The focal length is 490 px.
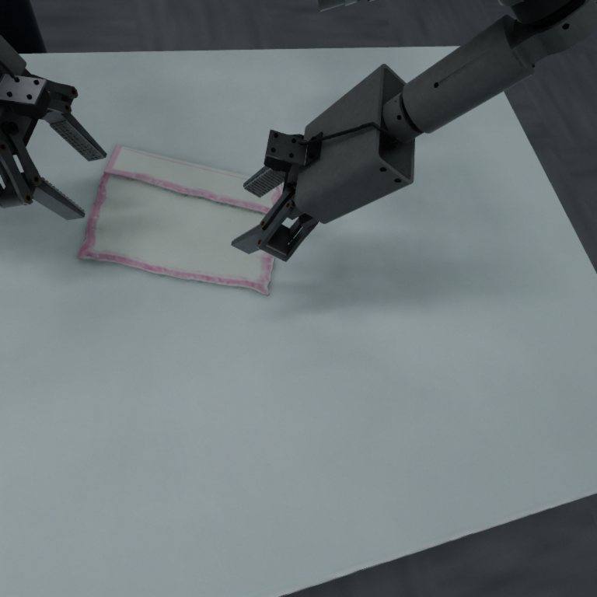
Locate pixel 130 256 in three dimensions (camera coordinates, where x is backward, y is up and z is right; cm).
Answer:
(-57.6, 4.9, -19.8)

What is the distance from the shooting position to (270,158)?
41.4cm

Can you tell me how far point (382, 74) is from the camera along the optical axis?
1.244 ft

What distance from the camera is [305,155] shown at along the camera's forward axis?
419 millimetres

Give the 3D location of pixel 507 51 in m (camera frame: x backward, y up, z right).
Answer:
(-0.295, 0.149, 0.126)

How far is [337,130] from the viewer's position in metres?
0.399

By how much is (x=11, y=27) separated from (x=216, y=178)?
1.475 ft

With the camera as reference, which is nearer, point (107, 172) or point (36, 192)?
point (36, 192)

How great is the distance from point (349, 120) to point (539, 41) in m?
0.145

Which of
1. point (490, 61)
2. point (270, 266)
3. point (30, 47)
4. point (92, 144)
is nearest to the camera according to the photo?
point (490, 61)

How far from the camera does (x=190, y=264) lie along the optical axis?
1.925 ft

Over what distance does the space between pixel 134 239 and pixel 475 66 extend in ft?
1.384

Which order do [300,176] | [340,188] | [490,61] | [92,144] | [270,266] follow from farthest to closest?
[270,266] → [92,144] → [300,176] → [340,188] → [490,61]

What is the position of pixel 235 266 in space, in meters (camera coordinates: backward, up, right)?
(-0.597, 0.039, -0.078)

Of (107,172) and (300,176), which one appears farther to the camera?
(107,172)

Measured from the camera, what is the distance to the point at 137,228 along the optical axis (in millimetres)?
592

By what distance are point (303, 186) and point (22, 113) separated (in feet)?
0.779

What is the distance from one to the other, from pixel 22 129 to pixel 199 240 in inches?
8.89

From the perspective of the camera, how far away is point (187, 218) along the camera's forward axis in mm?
611

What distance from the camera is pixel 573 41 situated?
275 millimetres

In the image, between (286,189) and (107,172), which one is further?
(107,172)

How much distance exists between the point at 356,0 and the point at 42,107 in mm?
332

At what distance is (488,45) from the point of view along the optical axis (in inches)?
11.83
